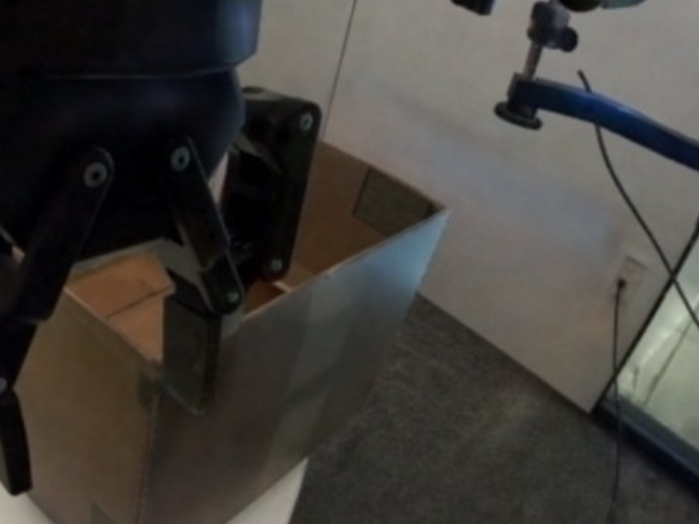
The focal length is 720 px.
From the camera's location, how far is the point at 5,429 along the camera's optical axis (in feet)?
0.550

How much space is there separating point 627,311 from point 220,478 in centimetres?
163.8

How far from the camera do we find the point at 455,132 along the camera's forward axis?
211.0 centimetres

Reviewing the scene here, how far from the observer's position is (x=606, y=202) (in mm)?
1879

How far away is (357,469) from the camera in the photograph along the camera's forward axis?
166.8cm

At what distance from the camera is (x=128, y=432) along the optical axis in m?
0.429

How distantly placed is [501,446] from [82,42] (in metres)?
1.881

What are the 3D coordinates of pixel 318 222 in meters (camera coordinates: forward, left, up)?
(0.747, 0.032, 0.042)

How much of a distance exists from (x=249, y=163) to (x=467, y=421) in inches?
70.39

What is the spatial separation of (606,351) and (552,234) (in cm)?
37.1

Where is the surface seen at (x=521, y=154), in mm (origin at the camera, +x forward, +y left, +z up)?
(1998, -492, 307)

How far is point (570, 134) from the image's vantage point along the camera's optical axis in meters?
1.887

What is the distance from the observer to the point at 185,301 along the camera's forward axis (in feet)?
0.728

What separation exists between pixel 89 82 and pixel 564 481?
6.208 ft

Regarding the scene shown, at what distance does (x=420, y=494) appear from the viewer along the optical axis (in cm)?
165.5

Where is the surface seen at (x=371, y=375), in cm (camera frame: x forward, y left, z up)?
(74.4, -2.3, -11.8)

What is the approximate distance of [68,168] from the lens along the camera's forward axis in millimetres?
151
